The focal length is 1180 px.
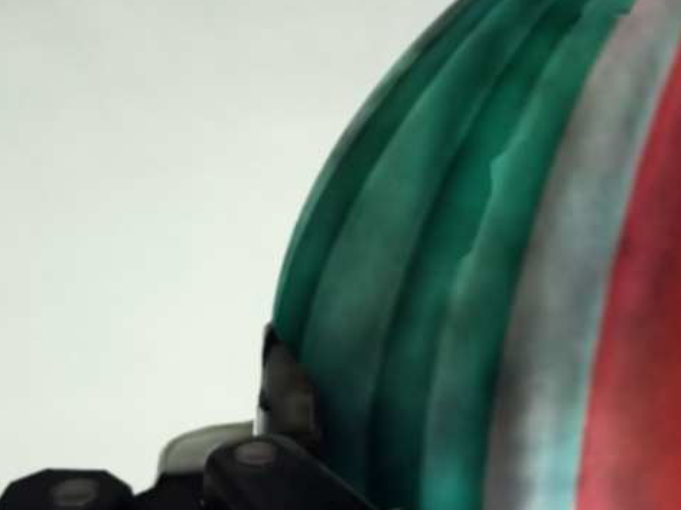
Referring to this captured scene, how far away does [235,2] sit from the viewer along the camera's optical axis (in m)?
0.29

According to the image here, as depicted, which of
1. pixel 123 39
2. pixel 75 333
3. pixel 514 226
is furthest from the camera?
pixel 75 333

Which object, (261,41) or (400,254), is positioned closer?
(400,254)

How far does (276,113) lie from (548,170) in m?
0.18

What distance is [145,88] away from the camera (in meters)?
0.30

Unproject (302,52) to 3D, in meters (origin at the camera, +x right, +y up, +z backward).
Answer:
(-0.010, 0.052, -0.301)

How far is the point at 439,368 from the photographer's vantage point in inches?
5.27

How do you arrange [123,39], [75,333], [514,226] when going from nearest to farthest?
[514,226] < [123,39] < [75,333]

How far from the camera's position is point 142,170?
12.16 inches

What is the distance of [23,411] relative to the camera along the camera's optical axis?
0.33 metres

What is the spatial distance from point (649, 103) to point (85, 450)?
242 mm

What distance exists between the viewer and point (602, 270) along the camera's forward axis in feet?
0.43

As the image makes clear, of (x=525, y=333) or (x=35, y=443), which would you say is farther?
(x=35, y=443)

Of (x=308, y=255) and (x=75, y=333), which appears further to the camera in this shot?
(x=75, y=333)

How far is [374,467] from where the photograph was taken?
13.9 centimetres

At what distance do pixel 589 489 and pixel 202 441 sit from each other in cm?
4.6

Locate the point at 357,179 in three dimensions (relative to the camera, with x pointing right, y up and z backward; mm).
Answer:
(2, 9, -147)

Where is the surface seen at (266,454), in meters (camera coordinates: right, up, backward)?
(-0.008, -0.021, -0.122)

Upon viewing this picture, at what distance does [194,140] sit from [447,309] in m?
0.18

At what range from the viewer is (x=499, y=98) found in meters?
0.14

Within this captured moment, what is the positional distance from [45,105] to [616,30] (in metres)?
0.20

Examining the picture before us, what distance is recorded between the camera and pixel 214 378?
331 mm

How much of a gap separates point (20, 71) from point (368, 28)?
0.291 feet
